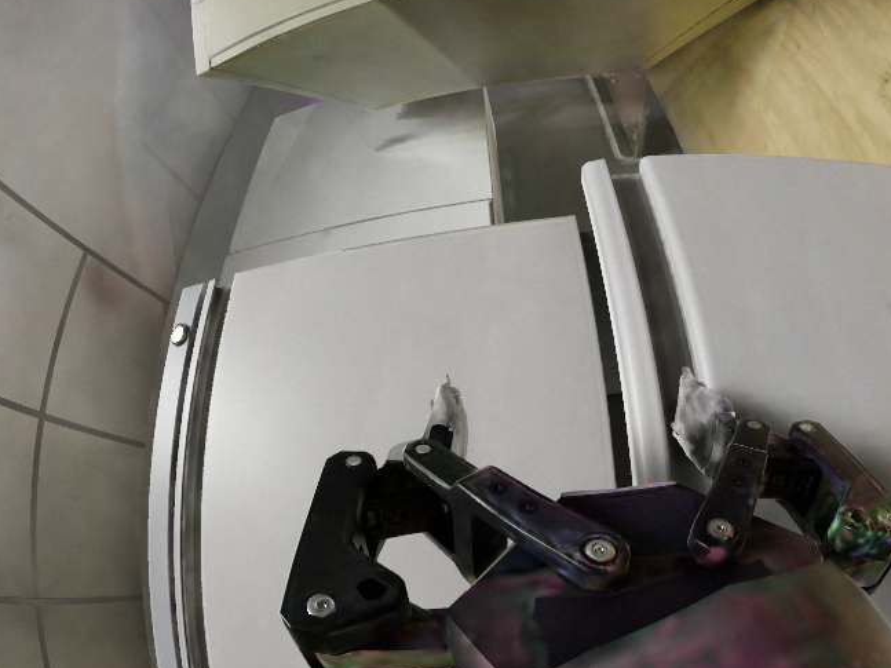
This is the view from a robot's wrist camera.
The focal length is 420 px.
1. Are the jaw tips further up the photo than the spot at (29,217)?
No.
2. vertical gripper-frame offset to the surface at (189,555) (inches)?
Jog 5.9 inches down.
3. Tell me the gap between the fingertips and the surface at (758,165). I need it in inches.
Distance is 7.0 inches.
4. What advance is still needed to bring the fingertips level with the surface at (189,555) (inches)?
0.6 inches or so.
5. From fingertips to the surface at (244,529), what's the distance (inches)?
8.5 inches from the fingertips.
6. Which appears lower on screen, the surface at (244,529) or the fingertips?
In the camera image, the surface at (244,529) appears lower than the fingertips.
